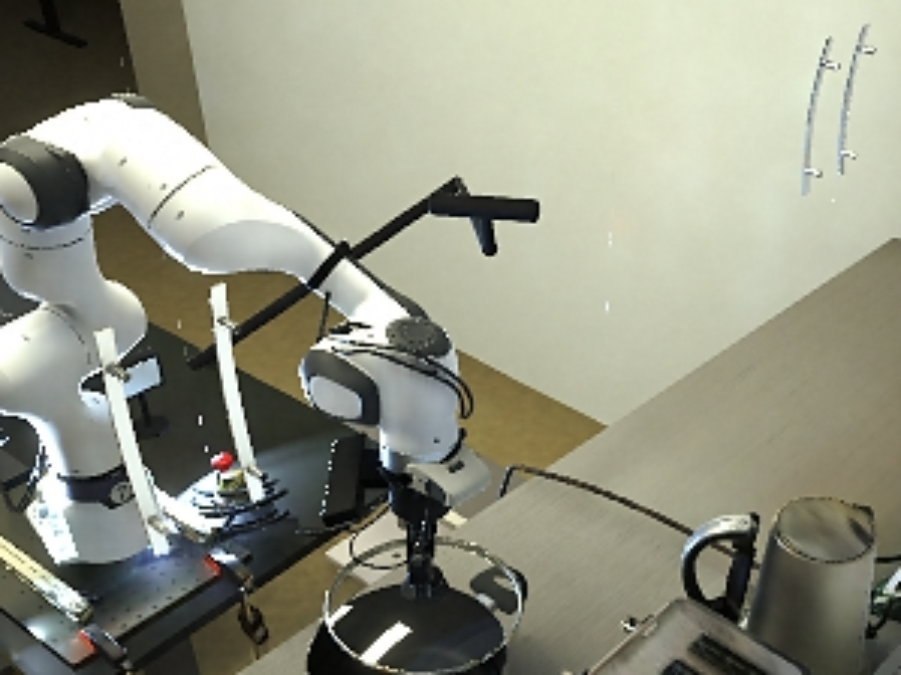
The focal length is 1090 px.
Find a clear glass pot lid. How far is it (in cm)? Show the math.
Location: (489, 610)
Opposite edges: (325, 607), (523, 607)
Size in pixels = 523 − 325 = 198 px
Actual size ≈ 24.7 cm
Depth = focal length × actual size / size in pixels = 1090 × 24.7 / 198 = 136.0 cm
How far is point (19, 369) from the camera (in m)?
1.38
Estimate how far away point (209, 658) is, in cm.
271.6
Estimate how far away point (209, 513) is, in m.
1.75
